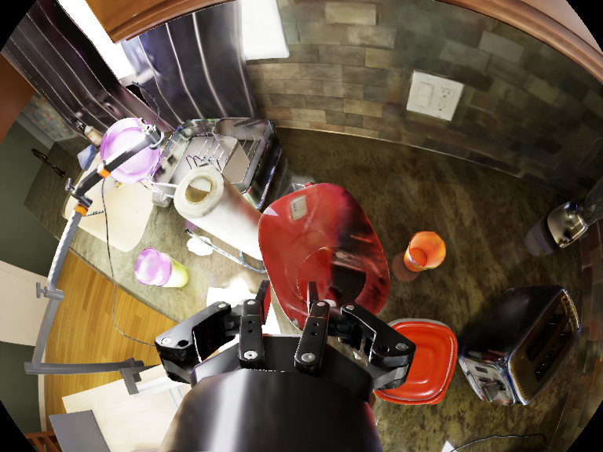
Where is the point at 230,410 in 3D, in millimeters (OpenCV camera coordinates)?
(-18, 47, 46)

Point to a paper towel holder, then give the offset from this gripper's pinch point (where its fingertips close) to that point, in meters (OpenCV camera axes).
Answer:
(261, 271), offset (-0.080, 0.047, 0.337)

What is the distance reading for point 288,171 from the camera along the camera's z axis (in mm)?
634

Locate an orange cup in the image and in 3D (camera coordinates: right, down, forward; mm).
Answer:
(433, 248), at (283, 48, 459)

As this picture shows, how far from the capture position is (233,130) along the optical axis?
0.62m

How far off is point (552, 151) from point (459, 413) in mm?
710

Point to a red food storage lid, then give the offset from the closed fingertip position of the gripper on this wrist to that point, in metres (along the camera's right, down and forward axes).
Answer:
(423, 333), offset (0.228, 0.137, 0.163)

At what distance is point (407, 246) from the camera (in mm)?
513

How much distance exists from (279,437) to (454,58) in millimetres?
565

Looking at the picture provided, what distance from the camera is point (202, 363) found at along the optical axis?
0.09m

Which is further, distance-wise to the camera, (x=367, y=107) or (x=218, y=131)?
(x=218, y=131)

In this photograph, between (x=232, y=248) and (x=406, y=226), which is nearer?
(x=406, y=226)

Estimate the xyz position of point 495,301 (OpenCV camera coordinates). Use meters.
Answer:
(0.449, 0.175, 0.407)

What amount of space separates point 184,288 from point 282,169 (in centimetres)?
40.9

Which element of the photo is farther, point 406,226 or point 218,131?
point 218,131

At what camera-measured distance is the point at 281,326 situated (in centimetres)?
49.1

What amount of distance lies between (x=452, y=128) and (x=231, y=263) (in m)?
0.66

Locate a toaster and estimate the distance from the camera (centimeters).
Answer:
[528, 333], 23.9 centimeters

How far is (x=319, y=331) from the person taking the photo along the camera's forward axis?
11.4 cm

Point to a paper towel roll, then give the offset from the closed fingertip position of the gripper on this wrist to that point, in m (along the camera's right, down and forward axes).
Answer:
(201,190), offset (-0.138, -0.108, 0.133)

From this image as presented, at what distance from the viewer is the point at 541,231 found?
0.45m

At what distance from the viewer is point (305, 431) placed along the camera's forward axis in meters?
0.04

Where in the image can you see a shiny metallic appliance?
(566, 225)
